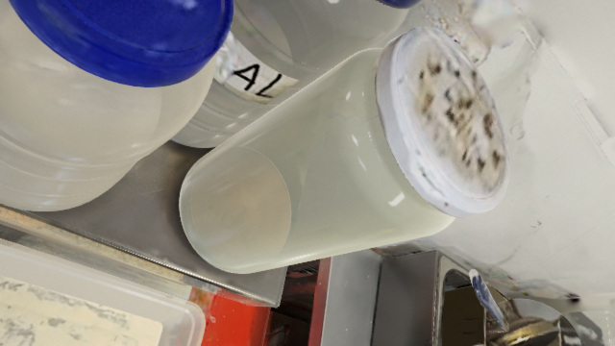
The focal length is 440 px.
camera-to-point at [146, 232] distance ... 0.29 m.
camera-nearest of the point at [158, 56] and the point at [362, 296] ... The point at [158, 56].
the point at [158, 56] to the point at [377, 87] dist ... 0.08 m.
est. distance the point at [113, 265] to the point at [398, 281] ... 0.59 m.
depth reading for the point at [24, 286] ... 0.52 m.
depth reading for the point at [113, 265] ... 0.60 m.
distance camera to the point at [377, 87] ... 0.17 m.
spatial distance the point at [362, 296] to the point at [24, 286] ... 0.64 m.
